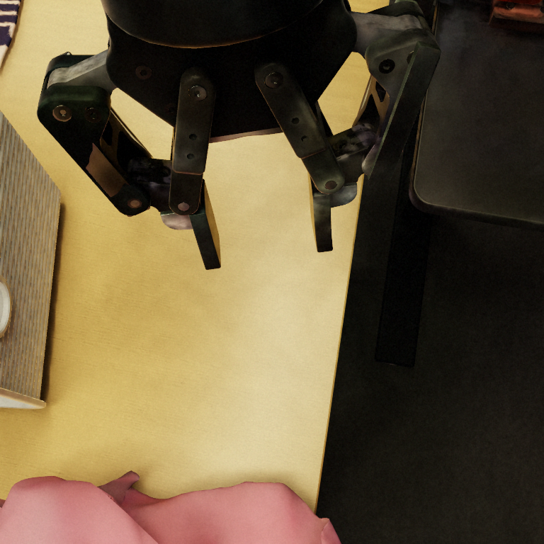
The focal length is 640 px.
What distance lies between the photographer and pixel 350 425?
45.74 inches

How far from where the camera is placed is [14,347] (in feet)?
1.29

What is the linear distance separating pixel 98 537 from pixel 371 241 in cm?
96.3

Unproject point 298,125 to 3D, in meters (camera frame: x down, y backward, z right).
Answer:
(-0.052, -0.227, 0.009)

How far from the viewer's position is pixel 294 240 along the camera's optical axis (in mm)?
484

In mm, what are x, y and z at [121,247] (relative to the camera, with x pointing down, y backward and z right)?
(-18, -485, -114)

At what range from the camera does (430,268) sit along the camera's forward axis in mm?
1238

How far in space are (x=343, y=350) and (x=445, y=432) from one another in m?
0.23

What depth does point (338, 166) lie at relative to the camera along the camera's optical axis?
25.1cm

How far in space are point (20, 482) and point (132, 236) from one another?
191mm

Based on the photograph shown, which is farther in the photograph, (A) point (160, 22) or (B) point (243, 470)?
(B) point (243, 470)

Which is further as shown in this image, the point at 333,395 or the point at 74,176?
the point at 333,395

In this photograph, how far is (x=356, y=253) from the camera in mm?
1248

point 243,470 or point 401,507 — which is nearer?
point 243,470

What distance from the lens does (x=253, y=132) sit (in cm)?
23.9

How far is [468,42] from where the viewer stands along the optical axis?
0.51 meters

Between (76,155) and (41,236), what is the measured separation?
0.22m

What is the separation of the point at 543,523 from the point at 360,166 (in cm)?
107.2

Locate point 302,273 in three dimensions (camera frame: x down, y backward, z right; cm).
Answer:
(0.1, -47.7, 2.3)

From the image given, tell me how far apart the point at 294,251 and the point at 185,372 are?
0.12m

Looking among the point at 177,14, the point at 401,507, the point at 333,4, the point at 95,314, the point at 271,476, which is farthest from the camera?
the point at 401,507

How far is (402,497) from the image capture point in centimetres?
112.8

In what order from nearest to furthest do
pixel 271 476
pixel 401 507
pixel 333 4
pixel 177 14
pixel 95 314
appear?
pixel 177 14
pixel 333 4
pixel 271 476
pixel 95 314
pixel 401 507
